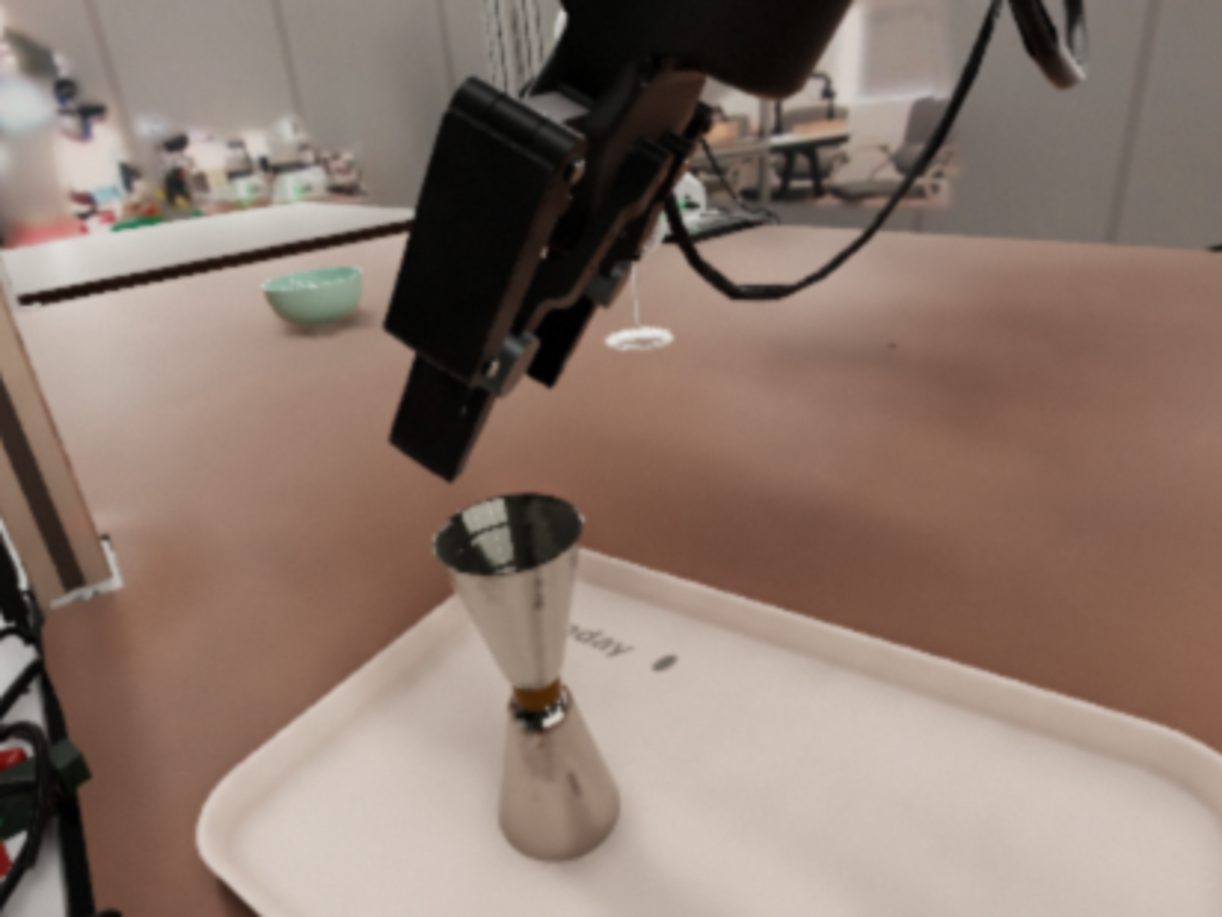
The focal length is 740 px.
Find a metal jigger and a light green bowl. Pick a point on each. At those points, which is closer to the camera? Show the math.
Metal jigger: pixel (520, 532), depth ≈ 25.0 cm
Light green bowl: pixel (292, 301), depth ≈ 96.7 cm
Depths: 25.0 < 96.7
Answer: metal jigger
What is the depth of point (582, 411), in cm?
63.1
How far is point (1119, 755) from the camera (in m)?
0.262
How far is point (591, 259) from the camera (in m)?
0.176
